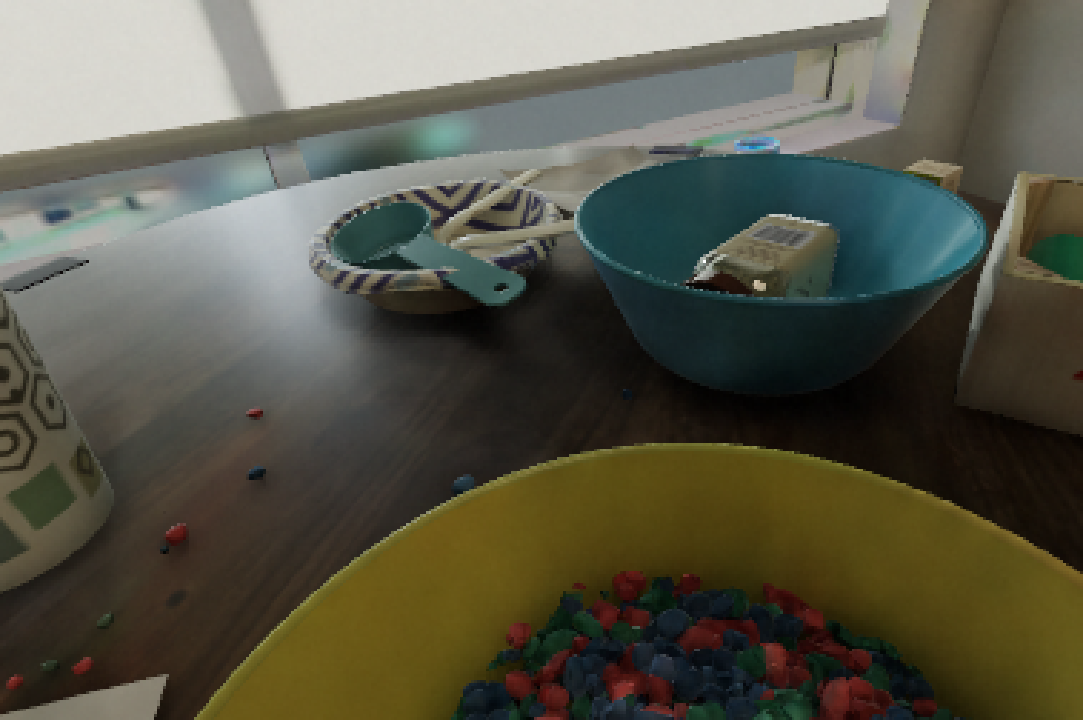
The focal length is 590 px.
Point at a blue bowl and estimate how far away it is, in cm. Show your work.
Pixel: (807, 341)
Edges: (600, 275), (962, 275)
Apparent size = 962 − 600 = 362 px
True size ≈ 13.3 cm
Depth = focal length × true size / apparent size = 590 × 13.3 / 362 = 21.7 cm
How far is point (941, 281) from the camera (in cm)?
20.7
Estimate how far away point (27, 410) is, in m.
0.19
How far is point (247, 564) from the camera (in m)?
0.21
